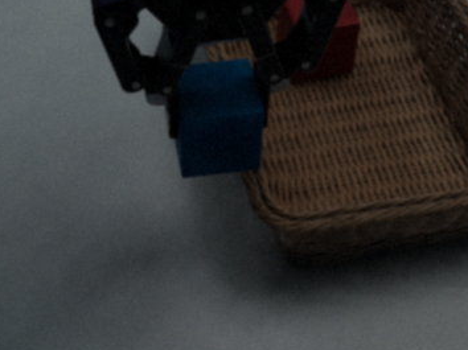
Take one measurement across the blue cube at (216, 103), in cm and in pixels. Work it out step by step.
Physical size ≈ 6.8 cm
Endpoints: (212, 62), (224, 172)
Size in pixels = √((224 − 212)² + (172 − 62)²) = 111 px
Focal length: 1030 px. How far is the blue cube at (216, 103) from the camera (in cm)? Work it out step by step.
Depth = focal length × physical size ÷ size in pixels = 1030 × 6.8 ÷ 111 = 63.1 cm
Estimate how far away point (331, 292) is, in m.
0.684
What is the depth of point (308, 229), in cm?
63.7
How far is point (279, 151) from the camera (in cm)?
76.0
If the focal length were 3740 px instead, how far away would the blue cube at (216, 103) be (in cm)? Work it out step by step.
Depth = focal length × physical size ÷ size in pixels = 3740 × 6.8 ÷ 111 = 229.1 cm
